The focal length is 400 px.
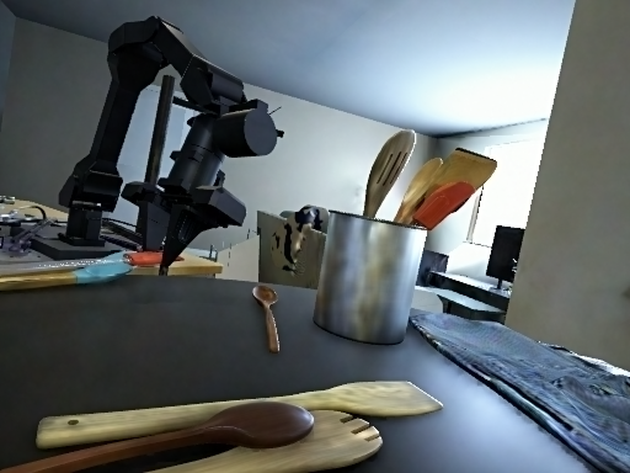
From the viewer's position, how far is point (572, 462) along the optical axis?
1.003ft

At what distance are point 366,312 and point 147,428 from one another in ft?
1.008

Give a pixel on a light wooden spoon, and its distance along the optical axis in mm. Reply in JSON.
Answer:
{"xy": [422, 182], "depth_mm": 623}

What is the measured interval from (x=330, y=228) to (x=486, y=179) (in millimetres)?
217

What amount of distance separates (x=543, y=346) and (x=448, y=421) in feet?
1.186

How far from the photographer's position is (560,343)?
3.408 ft

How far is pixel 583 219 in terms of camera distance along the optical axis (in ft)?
3.381

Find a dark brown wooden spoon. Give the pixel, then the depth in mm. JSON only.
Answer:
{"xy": [250, 418], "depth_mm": 244}

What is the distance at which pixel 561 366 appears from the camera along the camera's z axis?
0.546m

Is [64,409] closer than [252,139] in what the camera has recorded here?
Yes

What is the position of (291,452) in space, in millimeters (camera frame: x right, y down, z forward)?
(-14, 130, 239)

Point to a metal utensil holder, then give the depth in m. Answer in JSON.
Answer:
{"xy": [359, 262], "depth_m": 0.496}

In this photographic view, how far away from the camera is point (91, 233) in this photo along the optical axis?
29.82 inches

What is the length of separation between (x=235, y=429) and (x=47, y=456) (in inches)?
3.85

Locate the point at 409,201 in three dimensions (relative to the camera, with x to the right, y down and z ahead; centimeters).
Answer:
(14.5, -5.4, 61.1)

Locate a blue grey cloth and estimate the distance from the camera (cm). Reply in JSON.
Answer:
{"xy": [603, 416], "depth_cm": 37.3}

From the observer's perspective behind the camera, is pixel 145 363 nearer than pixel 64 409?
No

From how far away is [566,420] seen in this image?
13.52 inches

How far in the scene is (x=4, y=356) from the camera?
0.305 metres

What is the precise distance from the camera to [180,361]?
35.3cm

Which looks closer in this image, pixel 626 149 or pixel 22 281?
pixel 22 281
